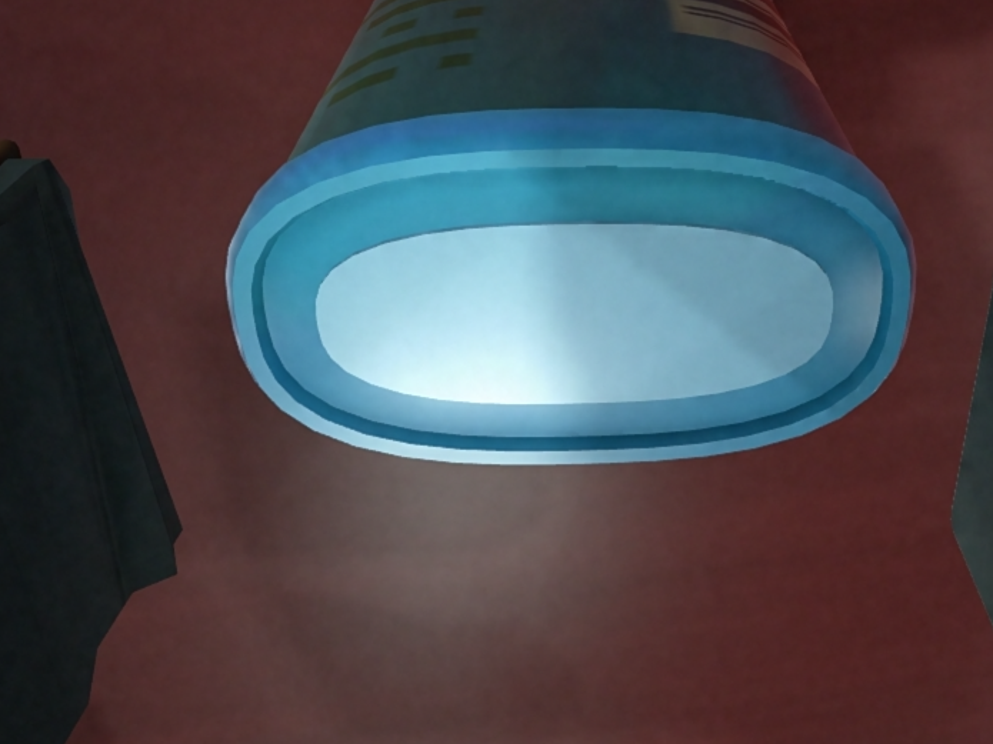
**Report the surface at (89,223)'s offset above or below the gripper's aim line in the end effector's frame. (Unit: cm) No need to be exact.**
down by 3 cm

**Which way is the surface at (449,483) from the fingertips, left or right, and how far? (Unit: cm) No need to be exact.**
left by 2 cm

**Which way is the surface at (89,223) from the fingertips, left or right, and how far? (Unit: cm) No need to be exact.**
left by 6 cm

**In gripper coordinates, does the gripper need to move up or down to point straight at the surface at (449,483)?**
down

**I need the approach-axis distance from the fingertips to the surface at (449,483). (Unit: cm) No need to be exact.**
8 cm

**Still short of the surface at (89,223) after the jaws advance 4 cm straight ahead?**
yes

